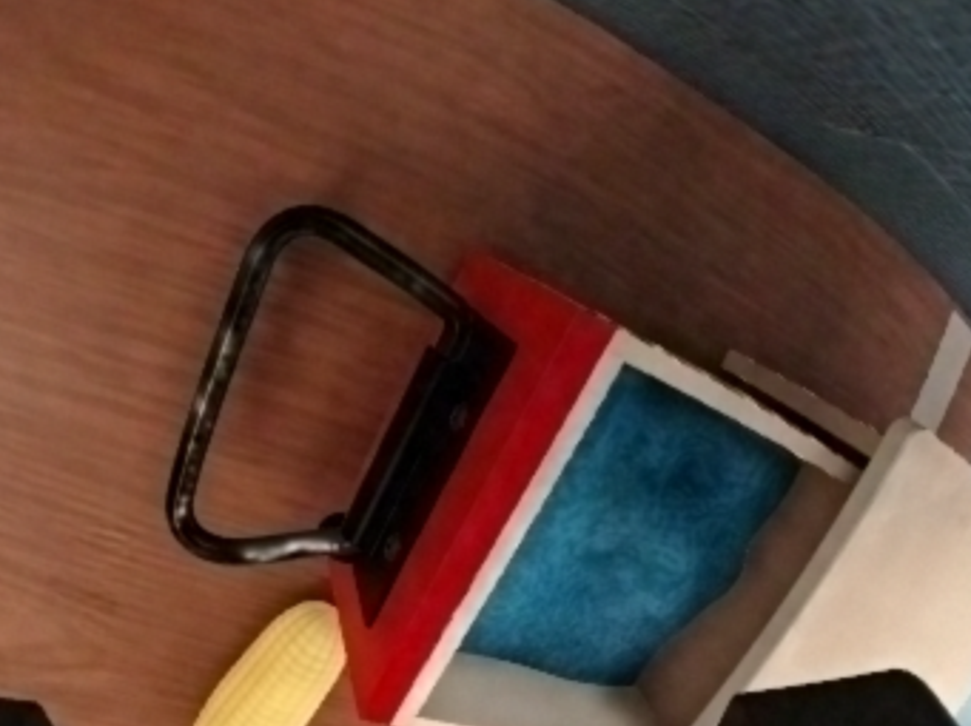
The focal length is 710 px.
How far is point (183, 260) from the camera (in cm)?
20.1
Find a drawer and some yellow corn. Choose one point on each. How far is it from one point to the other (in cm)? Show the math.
Drawer: pixel (468, 482), depth ≈ 16.0 cm
Yellow corn: pixel (286, 681), depth ≈ 23.5 cm
Offset in the image plane ≈ 9.1 cm
Depth offset = 23.5 − 16.0 = 7.5 cm
Straight-line distance = √(offset in the image plane² + depth offset²) = √(9.1² + 7.5²) = 11.8 cm
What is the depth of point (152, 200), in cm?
19.2
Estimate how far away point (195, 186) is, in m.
0.19
